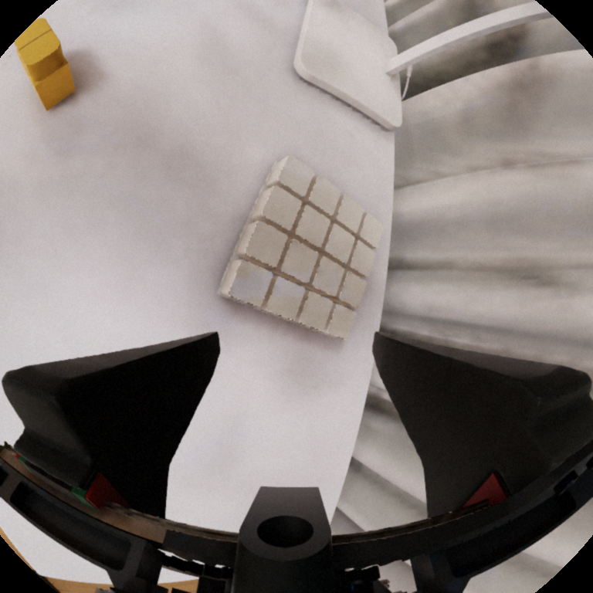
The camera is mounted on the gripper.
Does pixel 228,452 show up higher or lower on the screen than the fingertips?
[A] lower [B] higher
[A] lower
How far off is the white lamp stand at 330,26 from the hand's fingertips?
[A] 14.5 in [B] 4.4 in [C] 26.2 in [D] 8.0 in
[A] 14.5 in
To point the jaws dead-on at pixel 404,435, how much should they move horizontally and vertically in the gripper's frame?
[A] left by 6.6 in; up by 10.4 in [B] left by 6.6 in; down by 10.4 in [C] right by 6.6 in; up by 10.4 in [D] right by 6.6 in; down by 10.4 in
[D] right by 6.6 in; down by 10.4 in
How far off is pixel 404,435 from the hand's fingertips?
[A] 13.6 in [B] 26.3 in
[A] 13.6 in
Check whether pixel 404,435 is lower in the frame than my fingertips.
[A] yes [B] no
[A] yes
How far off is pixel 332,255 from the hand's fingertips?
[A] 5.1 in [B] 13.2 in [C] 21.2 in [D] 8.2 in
[A] 5.1 in
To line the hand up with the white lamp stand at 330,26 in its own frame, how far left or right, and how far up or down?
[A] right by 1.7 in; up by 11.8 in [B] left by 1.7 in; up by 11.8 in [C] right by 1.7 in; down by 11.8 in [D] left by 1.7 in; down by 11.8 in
[A] right by 1.7 in; up by 11.8 in
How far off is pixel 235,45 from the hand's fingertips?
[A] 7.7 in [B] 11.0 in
[B] 11.0 in
